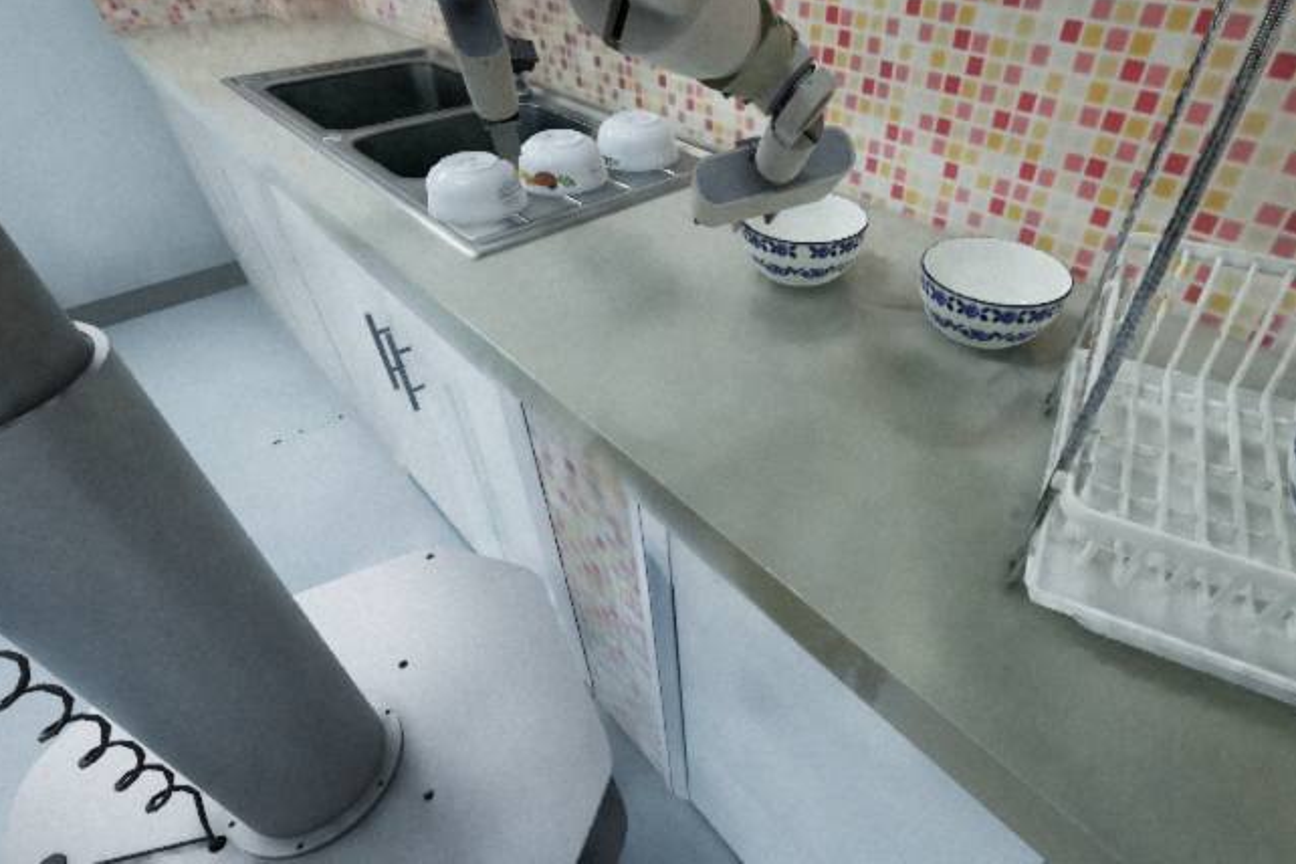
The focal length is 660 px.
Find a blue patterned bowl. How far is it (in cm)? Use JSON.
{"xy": [957, 295], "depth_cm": 65.0}
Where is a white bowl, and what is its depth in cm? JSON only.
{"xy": [574, 168], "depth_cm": 100.7}
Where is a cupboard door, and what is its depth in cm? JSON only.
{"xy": [473, 398], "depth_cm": 91.2}
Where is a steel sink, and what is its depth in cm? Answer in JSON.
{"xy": [374, 110], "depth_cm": 163.6}
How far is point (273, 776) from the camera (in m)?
0.648
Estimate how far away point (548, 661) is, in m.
0.899
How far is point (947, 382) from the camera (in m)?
0.657
